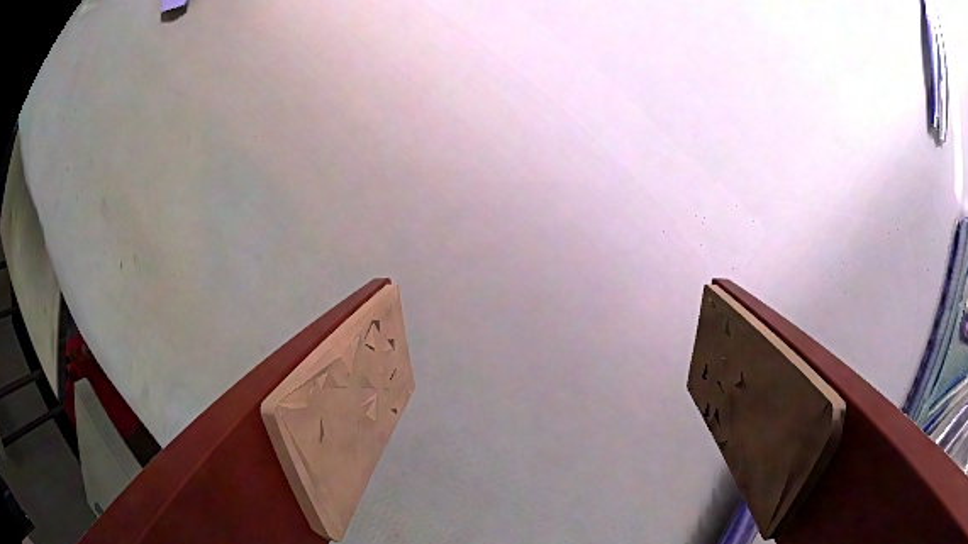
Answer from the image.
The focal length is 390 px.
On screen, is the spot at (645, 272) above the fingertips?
Yes.
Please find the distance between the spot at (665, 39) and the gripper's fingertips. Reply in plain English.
The Euclidean distance from the gripper fingertips to the spot at (665, 39) is 117 mm.
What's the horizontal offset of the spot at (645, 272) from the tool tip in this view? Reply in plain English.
The left-right offset of the spot at (645, 272) with respect to the end effector is 33 mm right.
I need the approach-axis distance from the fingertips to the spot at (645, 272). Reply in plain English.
For the fingertips to be even with the spot at (645, 272), the arm must advance 62 mm.
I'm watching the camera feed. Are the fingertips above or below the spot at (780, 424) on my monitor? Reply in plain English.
The fingertips appear above the spot at (780, 424) in the picture.
